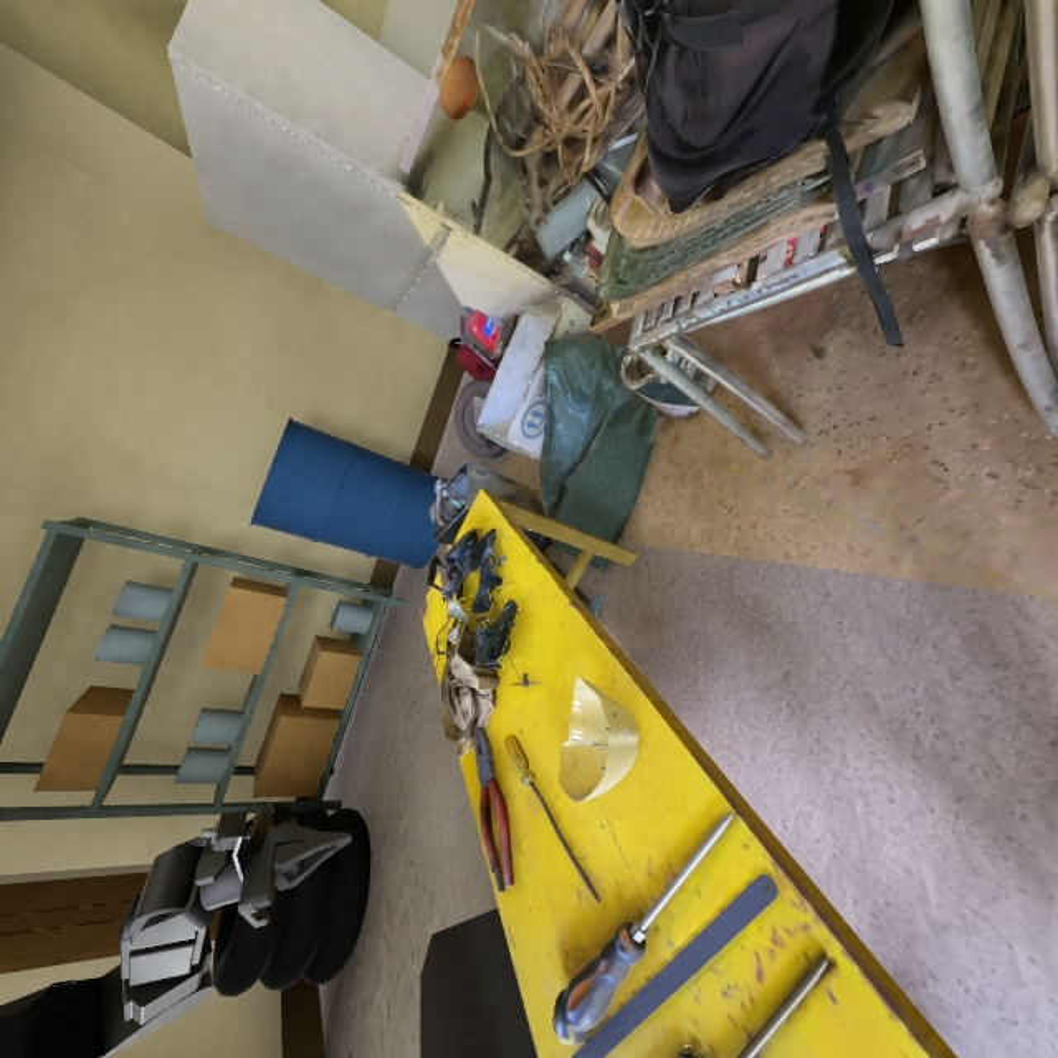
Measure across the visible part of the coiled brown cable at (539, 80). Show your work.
Actual size: about 33.7 cm
Edge pixels: (506, 151), (564, 30)
Apparent size = sqrt((564 - 506)^2 + (151 - 30)^2) = 134 px
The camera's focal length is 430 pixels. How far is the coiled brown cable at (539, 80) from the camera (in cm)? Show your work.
Depth = focal length * actual size / apparent size = 430 * 33.7 / 134 = 108.1 cm
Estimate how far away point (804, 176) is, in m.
0.41
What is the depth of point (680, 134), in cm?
42.1
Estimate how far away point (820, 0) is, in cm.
32.1
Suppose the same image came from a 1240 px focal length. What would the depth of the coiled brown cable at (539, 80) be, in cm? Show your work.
Depth = focal length * actual size / apparent size = 1240 * 33.7 / 134 = 311.9 cm
